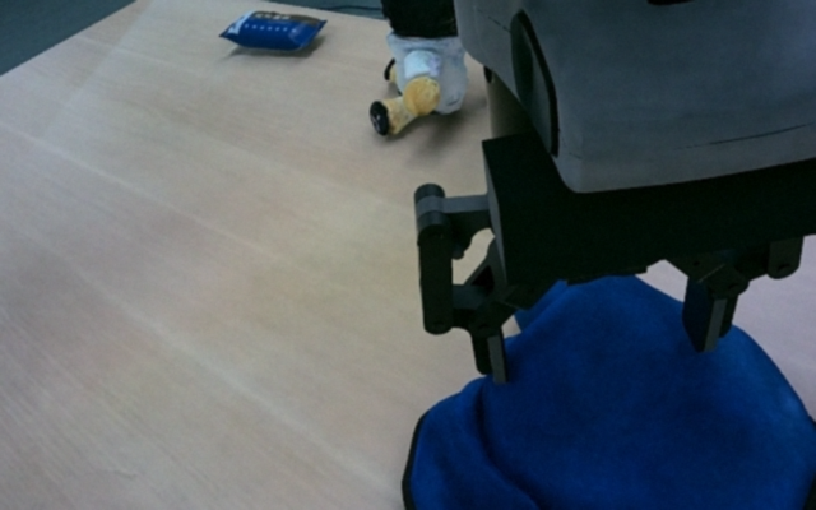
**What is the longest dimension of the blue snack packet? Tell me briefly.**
4.4 inches end to end.

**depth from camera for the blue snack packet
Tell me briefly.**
Estimated at 29.2 inches.

